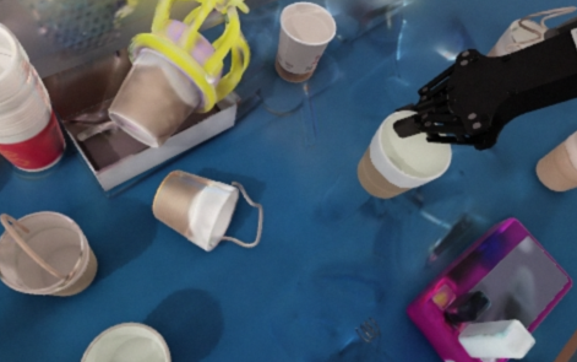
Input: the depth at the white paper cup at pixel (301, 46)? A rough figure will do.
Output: around 44cm
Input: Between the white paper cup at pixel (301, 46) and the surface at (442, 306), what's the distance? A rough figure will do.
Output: around 33cm
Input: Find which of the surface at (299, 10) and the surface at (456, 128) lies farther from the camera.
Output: the surface at (299, 10)
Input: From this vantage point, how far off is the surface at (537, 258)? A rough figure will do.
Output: around 43cm
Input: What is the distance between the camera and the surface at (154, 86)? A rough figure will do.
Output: around 32cm
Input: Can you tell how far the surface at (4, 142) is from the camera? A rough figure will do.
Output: around 31cm
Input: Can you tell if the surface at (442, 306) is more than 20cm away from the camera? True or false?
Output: true
